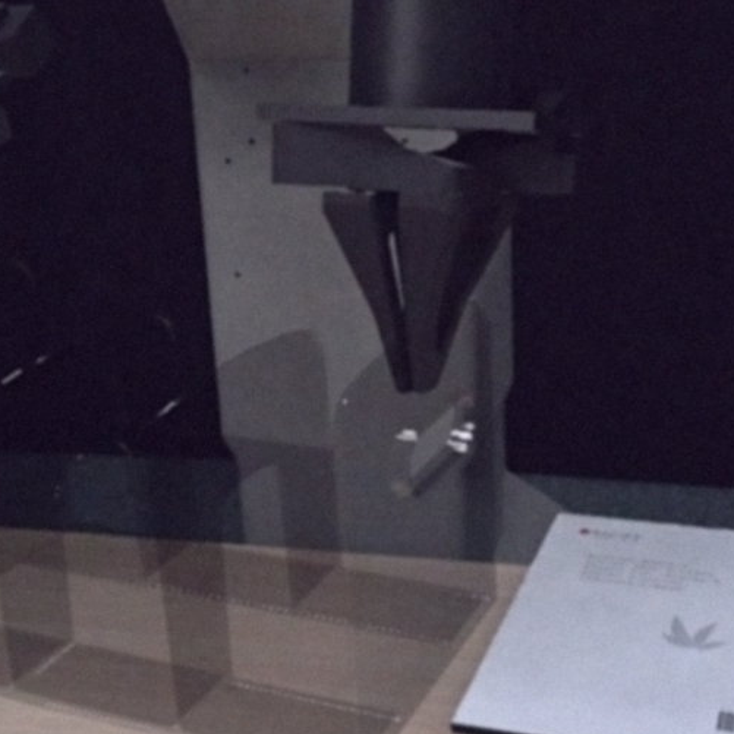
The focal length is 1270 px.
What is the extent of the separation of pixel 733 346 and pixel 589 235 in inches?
13.17

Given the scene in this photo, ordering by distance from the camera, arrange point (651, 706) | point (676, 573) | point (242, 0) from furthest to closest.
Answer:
point (242, 0) > point (676, 573) > point (651, 706)

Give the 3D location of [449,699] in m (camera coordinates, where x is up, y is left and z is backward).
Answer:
(-0.158, -0.039, -0.603)

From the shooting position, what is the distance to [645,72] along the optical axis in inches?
84.27

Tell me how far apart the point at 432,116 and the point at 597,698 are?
258 millimetres

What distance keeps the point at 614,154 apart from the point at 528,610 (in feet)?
5.603

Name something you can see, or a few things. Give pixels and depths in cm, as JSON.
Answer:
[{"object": "transparent book stand", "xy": [122, 580], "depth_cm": 47.2}]

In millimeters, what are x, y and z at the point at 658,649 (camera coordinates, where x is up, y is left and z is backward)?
(-126, -129, -558)

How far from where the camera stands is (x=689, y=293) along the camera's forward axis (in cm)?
226.6

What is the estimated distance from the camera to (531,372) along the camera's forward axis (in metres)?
2.386

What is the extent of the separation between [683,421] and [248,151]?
5.470ft

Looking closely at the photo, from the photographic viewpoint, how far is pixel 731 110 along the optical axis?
2151 mm

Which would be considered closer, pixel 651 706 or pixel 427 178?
pixel 427 178

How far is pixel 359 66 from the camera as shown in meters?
0.432

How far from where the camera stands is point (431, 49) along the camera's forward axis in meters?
0.417

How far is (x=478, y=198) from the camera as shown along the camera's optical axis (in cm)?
43.3

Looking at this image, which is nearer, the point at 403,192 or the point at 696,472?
the point at 403,192

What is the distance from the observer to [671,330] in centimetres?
228.3
